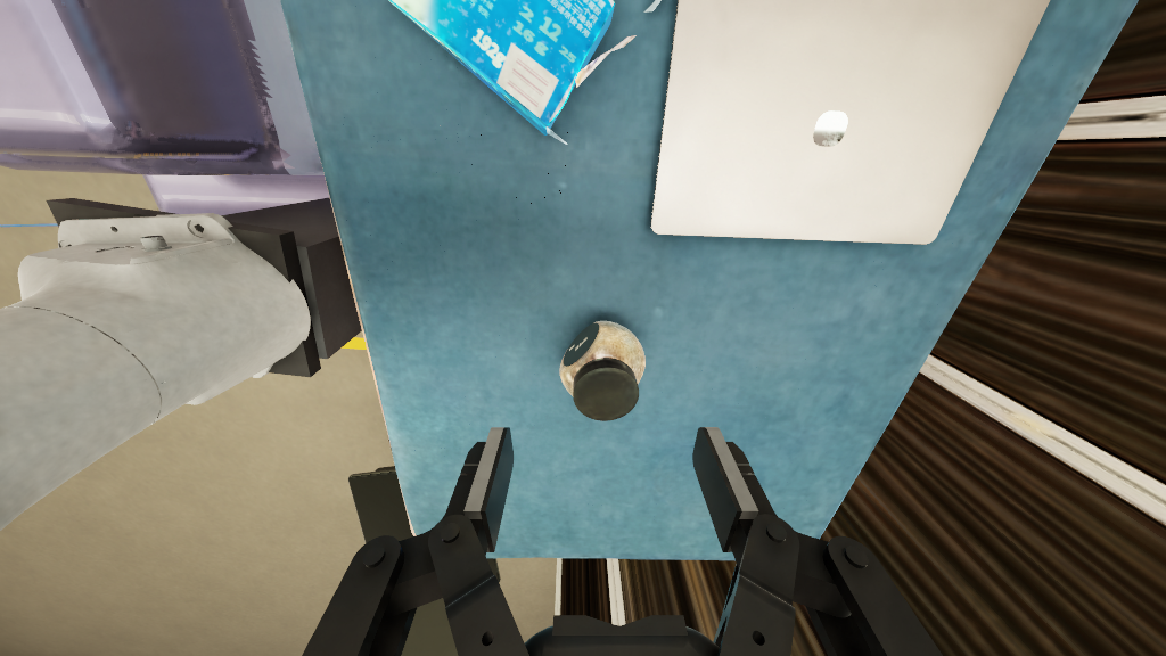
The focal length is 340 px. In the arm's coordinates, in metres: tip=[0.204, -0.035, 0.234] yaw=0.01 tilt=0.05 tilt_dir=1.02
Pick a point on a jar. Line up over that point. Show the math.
Jar: at (576, 357)
Spot straight below the gripper: (584, 263)
Offset right in the image ~ -0.010 m
Offset up in the image ~ -0.085 m
Image right, in the arm's axes = (cos(yaw), sin(yaw)) = (cos(0.01), sin(0.01)) = (1.000, 0.010)
Image up, in the arm's axes = (-sin(yaw), cos(yaw)) = (-0.010, 1.000)
Move = offset right * image right + offset up * image up = -0.010 * (1.000, 0.010) + (-0.085) * (-0.010, 1.000) = (-0.009, -0.085) m
New position = tip + move = (0.204, -0.035) + (-0.009, -0.085) = (0.195, -0.120) m
Length of the move = sqrt((-0.009)**2 + (-0.085)**2) = 0.085 m
Lined up before moving (within 0.02 m)? 0.085 >= 0.02, so no
